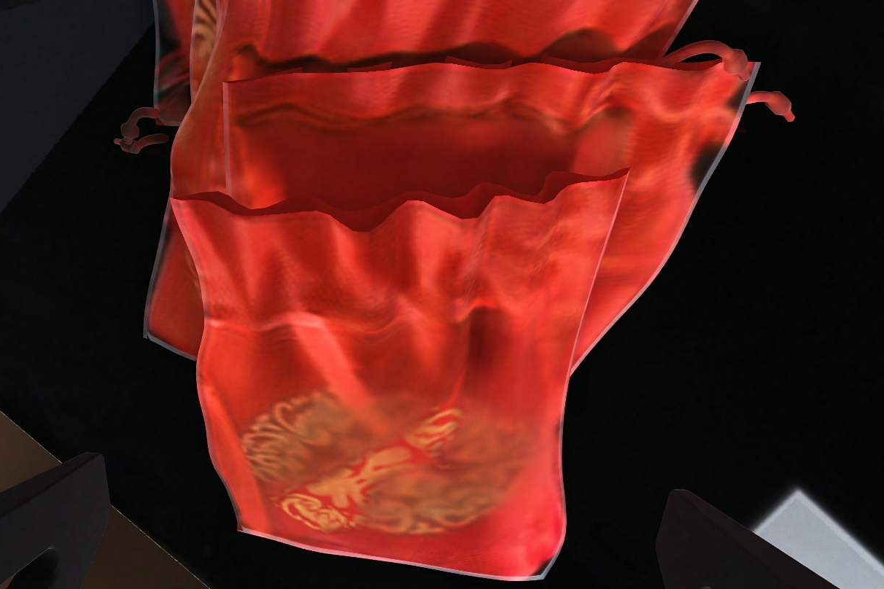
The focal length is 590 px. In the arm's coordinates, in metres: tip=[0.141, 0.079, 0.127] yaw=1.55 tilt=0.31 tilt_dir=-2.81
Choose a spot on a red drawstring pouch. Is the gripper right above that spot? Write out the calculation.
Red drawstring pouch: pixel (419, 452)
Spot straight below the gripper: (412, 415)
Offset right in the picture ≈ 0.002 m
Offset up in the picture ≈ -0.012 m
Picture right, in the arm's axes = (cos(yaw), sin(yaw)) = (cos(1.55), sin(1.55)) = (0.021, 1.000)
Picture up, in the arm's axes = (-sin(yaw), cos(yaw)) = (-1.000, 0.021)
Move = offset right × picture right + offset up × picture up = 0.002 × (0.021, 1.000) + (-0.012) × (-1.000, 0.021) = (0.012, 0.002) m
Target = tip + move = (0.141, 0.079) + (0.012, 0.002) = (0.153, 0.081) m
Distance to move = √(0.012² + 0.002²) = 0.012 m
Lined up (within 0.02 m)? 0.012 < 0.02, so yes
